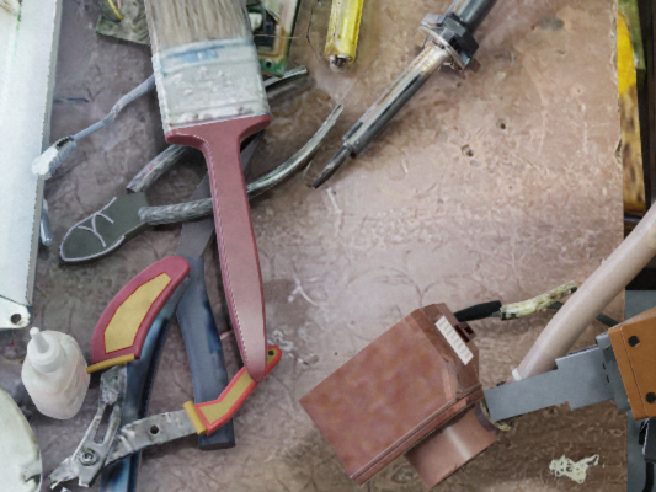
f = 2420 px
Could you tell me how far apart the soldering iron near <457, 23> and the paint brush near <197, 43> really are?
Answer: 0.14 metres
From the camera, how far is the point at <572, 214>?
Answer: 1.32 metres
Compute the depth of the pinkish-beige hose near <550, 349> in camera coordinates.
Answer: 1.17 metres
